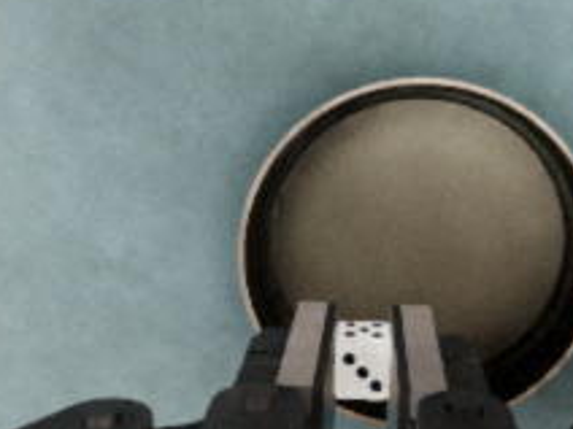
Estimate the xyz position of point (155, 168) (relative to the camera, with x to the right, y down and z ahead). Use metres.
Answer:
(-0.031, -0.011, 0.224)

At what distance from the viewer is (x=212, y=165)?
222 millimetres

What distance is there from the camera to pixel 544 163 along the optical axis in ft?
0.675

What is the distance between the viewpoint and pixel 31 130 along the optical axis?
0.225 meters

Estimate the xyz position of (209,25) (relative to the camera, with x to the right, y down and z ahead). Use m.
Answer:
(-0.018, -0.045, 0.214)

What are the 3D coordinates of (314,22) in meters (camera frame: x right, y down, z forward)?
(0.007, -0.045, 0.211)

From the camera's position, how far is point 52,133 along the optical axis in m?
0.224

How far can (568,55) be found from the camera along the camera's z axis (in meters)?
0.207

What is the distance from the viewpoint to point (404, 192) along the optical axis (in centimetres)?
21.5

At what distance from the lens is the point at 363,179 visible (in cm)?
21.5

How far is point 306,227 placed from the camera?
0.220 metres

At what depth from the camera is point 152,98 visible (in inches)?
8.65
